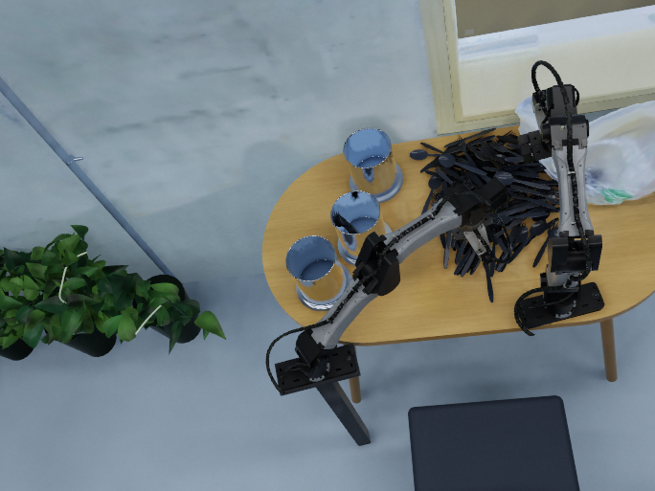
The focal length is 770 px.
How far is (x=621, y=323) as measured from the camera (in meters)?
2.635

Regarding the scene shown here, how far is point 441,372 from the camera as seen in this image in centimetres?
267.9

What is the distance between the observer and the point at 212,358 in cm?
287.4

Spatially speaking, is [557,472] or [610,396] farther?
[610,396]

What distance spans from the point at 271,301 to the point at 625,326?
1246 millimetres

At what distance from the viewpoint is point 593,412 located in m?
2.524

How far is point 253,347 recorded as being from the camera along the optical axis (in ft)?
9.383

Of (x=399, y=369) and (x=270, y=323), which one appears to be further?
(x=270, y=323)

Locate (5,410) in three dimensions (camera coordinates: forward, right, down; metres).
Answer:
(2.948, -1.243, 0.636)

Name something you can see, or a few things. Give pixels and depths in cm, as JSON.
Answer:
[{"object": "silver metal container", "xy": [368, 165], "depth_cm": 220.0}, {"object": "plastic bag", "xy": [646, 133], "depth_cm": 198.8}]

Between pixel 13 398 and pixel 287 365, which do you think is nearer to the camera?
pixel 287 365

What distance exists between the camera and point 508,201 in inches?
70.76

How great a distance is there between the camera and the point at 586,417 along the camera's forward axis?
8.269 ft

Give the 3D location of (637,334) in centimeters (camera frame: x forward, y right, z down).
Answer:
(260.8, 102.3, 29.4)

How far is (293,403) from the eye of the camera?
8.967 feet

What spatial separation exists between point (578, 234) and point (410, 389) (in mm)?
1302

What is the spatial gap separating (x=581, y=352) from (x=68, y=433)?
6.085 feet

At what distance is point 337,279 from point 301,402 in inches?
34.85
